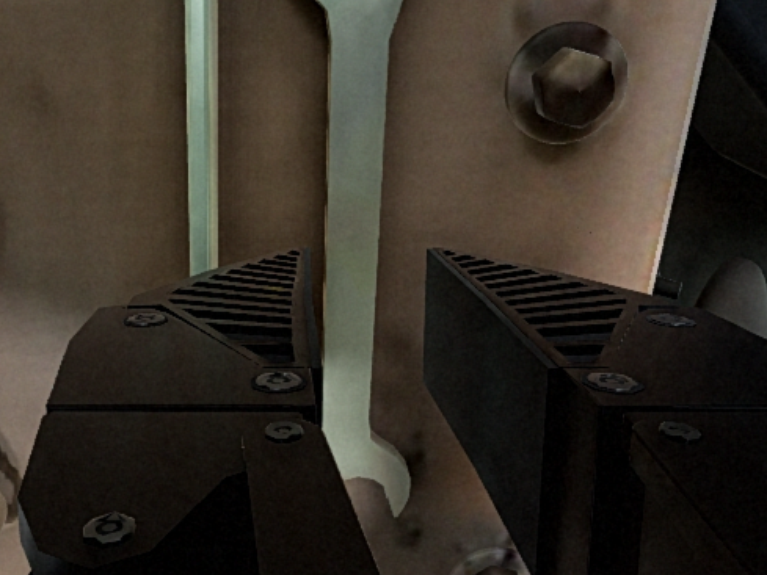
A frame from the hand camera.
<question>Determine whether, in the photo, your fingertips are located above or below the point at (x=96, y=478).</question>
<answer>Above</answer>
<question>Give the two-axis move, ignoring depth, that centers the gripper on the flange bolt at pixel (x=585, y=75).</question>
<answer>Right by 43 mm, then up by 47 mm</answer>
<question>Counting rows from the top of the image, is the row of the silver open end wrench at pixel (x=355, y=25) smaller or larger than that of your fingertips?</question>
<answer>Smaller</answer>
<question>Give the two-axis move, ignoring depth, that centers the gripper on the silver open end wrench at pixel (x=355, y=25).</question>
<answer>Left by 3 mm, then up by 56 mm</answer>
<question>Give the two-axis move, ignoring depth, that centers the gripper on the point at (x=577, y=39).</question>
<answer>Right by 42 mm, then up by 54 mm</answer>
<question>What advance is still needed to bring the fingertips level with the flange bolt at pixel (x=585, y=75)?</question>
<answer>7 mm</answer>
